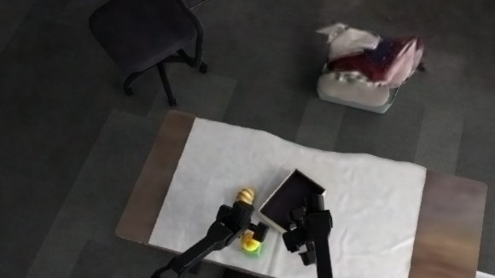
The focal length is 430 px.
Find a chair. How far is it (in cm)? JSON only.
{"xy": [145, 41], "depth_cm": 244.2}
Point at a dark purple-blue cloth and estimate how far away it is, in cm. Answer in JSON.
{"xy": [384, 49], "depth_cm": 270.4}
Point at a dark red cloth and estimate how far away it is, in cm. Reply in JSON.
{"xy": [343, 65], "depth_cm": 264.6}
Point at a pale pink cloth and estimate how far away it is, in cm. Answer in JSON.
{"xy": [412, 56], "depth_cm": 266.4}
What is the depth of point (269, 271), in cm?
164.3
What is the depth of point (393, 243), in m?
1.662
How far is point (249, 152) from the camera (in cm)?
183.8
